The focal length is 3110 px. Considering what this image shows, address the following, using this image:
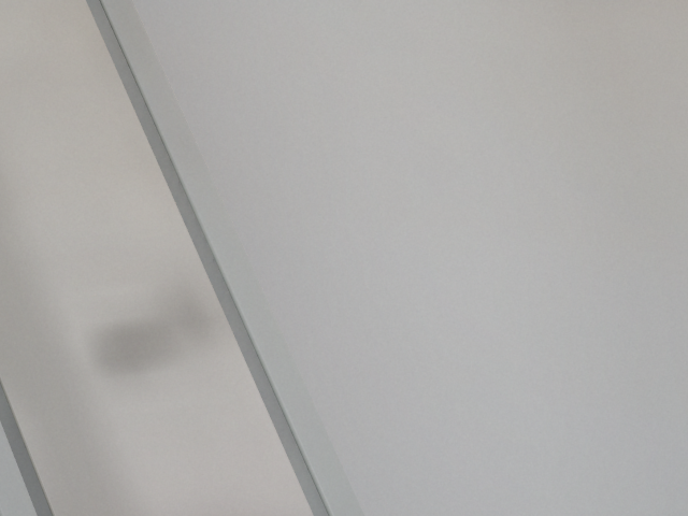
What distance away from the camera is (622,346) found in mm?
608

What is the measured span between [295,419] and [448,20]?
0.112 m

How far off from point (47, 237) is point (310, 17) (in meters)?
0.085

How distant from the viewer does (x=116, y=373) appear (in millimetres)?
569

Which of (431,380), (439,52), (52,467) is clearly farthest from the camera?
(439,52)

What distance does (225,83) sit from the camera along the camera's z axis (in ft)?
2.034

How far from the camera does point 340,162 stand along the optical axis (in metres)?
0.616

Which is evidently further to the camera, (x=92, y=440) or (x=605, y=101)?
(x=605, y=101)

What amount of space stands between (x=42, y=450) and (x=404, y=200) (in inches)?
3.94

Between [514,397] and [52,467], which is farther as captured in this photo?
[514,397]

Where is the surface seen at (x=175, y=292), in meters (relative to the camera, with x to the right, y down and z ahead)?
(-0.032, 0.007, 0.584)

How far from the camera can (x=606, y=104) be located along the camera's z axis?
64.5cm

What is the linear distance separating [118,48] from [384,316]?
7.7 centimetres

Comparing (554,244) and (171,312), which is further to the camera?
(554,244)

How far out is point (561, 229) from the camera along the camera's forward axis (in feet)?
2.039

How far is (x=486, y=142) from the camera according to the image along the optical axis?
24.79 inches

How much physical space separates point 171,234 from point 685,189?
113 millimetres

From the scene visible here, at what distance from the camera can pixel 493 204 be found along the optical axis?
24.42 inches

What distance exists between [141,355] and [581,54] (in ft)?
0.433

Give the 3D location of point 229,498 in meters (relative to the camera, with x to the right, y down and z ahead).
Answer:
(-0.021, 0.043, 0.560)

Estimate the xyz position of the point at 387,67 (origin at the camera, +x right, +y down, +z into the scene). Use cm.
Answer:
(0.9, -3.9, 63.5)

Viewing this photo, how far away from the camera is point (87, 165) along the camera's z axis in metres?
0.597

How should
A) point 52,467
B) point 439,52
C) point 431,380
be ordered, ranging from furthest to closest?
point 439,52 → point 431,380 → point 52,467
